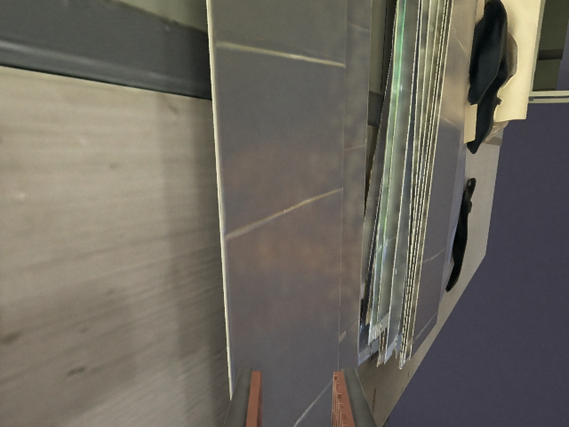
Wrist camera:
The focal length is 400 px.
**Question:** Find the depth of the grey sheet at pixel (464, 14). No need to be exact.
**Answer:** Its depth is about 32 cm.

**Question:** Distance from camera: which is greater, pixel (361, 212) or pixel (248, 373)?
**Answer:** Pixel (361, 212), by depth.

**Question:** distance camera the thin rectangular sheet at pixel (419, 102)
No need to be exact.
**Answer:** I'd estimate 29 cm.

